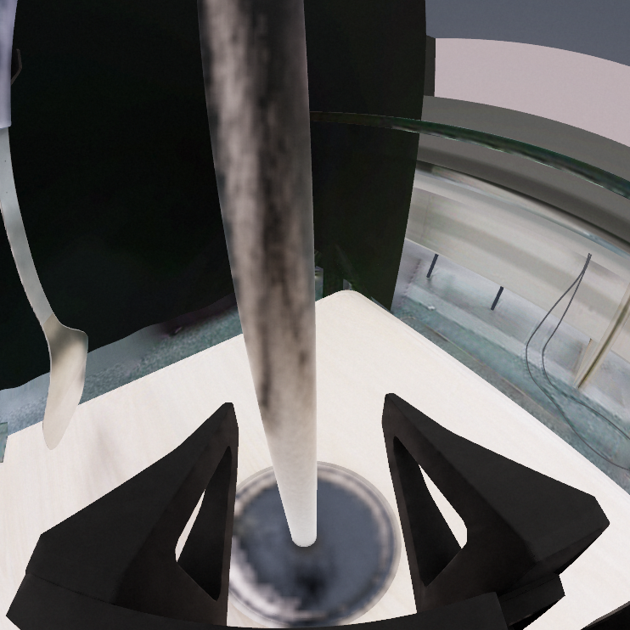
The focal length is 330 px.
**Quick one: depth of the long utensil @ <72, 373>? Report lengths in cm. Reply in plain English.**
Close to 19.4 cm.

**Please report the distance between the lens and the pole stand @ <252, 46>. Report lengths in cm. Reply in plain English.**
Estimated at 3.5 cm.

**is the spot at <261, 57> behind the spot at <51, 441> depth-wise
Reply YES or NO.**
NO

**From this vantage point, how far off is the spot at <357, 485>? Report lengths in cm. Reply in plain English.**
24.0 cm, roughly.

